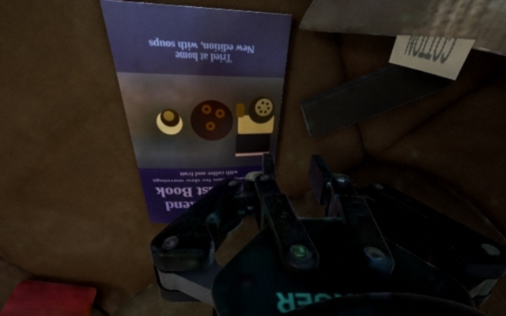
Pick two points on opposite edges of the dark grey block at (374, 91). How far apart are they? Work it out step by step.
Real size ≈ 4.3 cm
Endpoints: (367, 73), (382, 112)
Apparent size = √((382 − 367)² + (112 − 73)²) = 42 px
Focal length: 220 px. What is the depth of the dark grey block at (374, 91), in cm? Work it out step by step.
Distance = focal length × real size / apparent size = 220 × 4.3 / 42 = 22.5 cm
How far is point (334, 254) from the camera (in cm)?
8.1
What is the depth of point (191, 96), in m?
0.21
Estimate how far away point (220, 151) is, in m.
0.24
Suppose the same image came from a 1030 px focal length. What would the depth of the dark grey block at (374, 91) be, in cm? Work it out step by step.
Distance = focal length × real size / apparent size = 1030 × 4.3 / 42 = 105.5 cm
